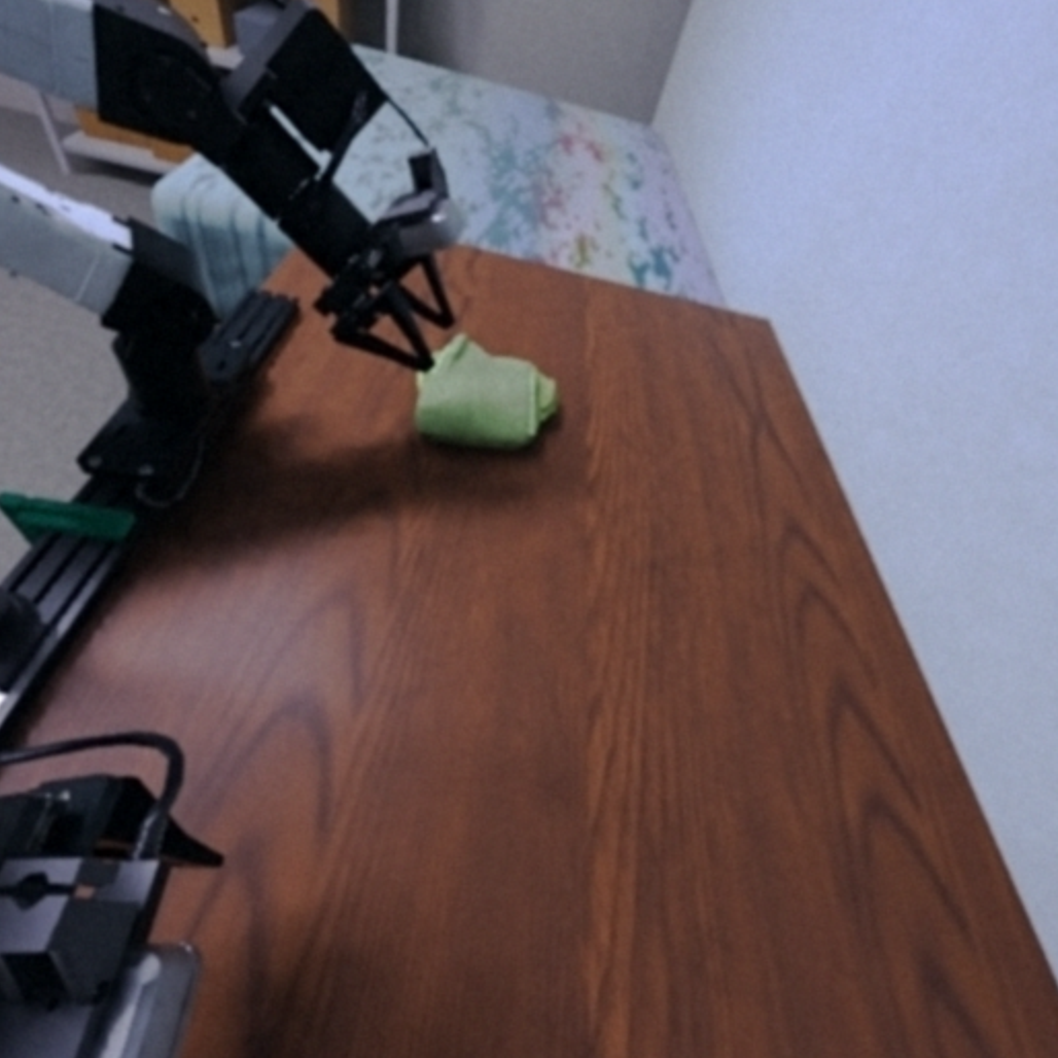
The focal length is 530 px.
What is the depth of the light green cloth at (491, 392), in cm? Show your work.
True size: about 16.4 cm
Endpoints: (420, 386), (557, 399)
Size in pixels = sqrt((557 - 420)^2 + (399 - 386)^2) = 138 px
Distance from the camera = focal length * true size / size in pixels = 530 * 16.4 / 138 = 63.0 cm
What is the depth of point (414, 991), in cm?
30.9
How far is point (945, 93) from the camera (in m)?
0.655
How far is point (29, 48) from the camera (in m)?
0.285
